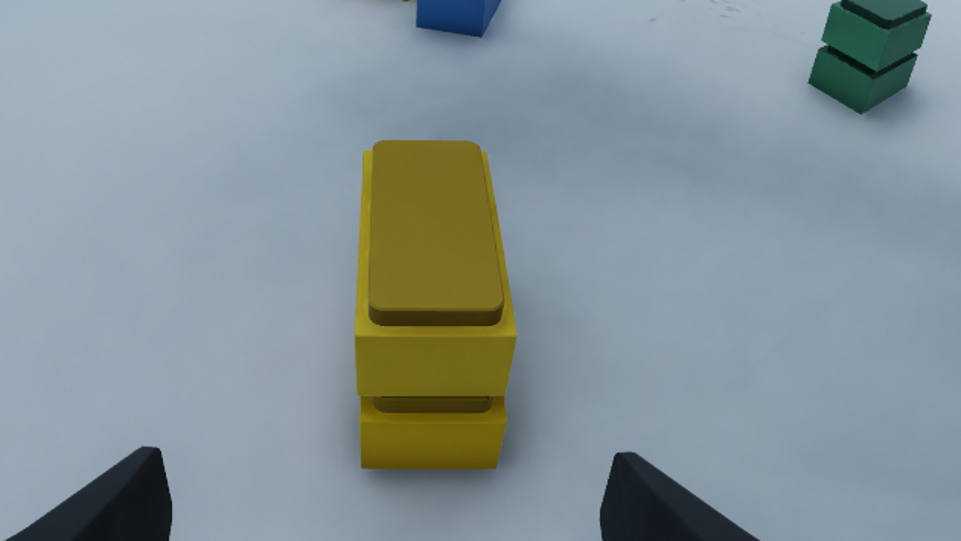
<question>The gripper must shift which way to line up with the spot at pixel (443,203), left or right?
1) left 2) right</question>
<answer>2)</answer>
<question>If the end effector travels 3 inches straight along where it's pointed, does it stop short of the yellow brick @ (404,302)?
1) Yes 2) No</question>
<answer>2)</answer>
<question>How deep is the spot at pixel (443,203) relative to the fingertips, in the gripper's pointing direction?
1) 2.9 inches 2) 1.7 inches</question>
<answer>1)</answer>
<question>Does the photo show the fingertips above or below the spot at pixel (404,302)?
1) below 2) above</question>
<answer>1)</answer>
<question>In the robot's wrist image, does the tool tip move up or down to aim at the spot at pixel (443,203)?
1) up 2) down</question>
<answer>1)</answer>
